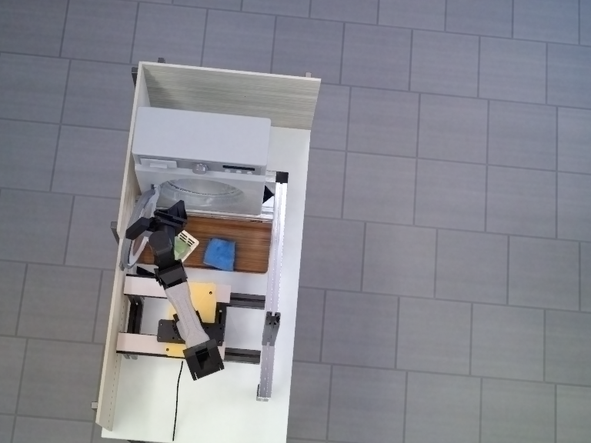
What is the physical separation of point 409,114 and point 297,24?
2.108 ft

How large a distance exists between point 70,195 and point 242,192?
1305mm

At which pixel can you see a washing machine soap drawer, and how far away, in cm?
(159, 162), 283.2 cm

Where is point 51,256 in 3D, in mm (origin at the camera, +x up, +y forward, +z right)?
(-143, 4075, -994)

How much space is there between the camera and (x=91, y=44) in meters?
4.344

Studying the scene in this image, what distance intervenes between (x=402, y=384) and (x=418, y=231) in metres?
0.649

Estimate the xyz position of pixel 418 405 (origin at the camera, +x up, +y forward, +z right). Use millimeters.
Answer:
(-738, 3999, 492)

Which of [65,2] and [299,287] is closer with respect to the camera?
[299,287]

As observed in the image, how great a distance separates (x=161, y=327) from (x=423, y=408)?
1398 mm

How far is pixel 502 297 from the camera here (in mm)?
4145

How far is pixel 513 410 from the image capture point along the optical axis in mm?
4018

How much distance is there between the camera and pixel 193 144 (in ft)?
9.204

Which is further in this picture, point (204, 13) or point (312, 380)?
point (204, 13)

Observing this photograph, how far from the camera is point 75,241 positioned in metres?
4.098

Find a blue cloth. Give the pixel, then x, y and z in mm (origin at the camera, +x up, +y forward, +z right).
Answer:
(215,255), at (-110, 3212, -256)

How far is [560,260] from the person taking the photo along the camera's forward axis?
420.4 centimetres

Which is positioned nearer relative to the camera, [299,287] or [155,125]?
[155,125]

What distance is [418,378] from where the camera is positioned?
4.030 metres

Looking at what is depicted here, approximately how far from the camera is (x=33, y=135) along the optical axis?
4.212 meters
